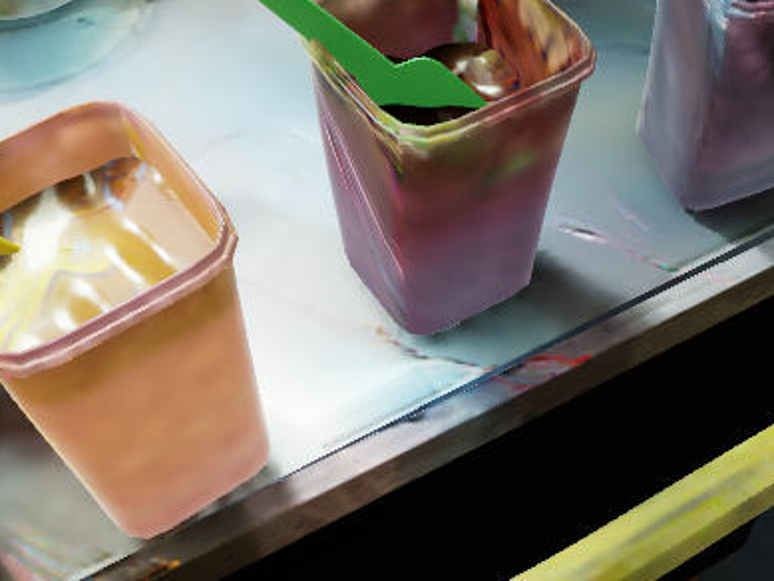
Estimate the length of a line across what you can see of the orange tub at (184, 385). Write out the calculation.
Real span ≈ 16.8 cm
Edges: (1, 139), (234, 488)
Span in the image = √((234 - 1)² + (488 - 139)²) = 420 px
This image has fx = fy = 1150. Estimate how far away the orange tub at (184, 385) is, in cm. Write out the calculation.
Depth = focal length · real span / span in the image = 1150 · 16.8 / 420 = 46.0 cm
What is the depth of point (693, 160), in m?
0.584
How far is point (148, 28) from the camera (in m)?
0.670
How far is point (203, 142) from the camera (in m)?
0.625
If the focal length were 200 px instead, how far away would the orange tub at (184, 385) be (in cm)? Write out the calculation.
Depth = focal length · real span / span in the image = 200 · 16.8 / 420 = 8.0 cm
